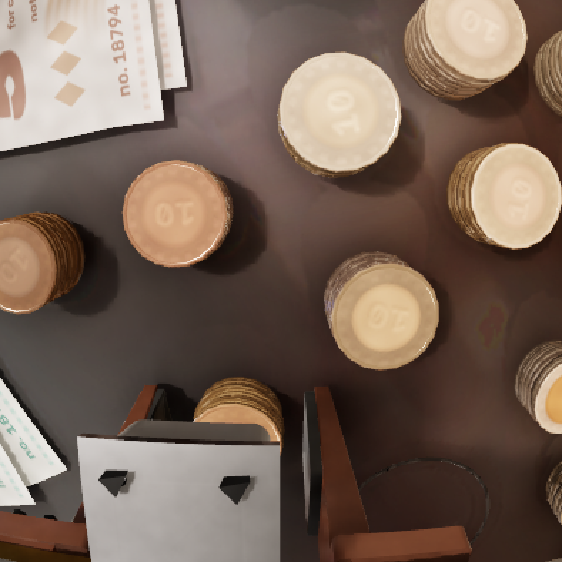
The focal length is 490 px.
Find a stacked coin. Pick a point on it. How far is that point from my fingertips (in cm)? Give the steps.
Where the fingertips would meet: at (237, 422), depth: about 14.9 cm
Stacked coin: at (404, 301), depth: about 12.1 cm
Ahead = object depth - fingertip depth = 12.1 - 14.9 = -2.8 cm
Right of the fingertips: about 4.5 cm
Down from the fingertips: about -3.8 cm
Total distance = sqrt(ahead^2 + right^2 + down^2) = sqrt((-2.8)^2 + 4.5^2 + (-3.8)^2) = 6.5 cm
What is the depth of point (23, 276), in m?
0.12
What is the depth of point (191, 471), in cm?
6.0
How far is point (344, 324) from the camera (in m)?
0.12
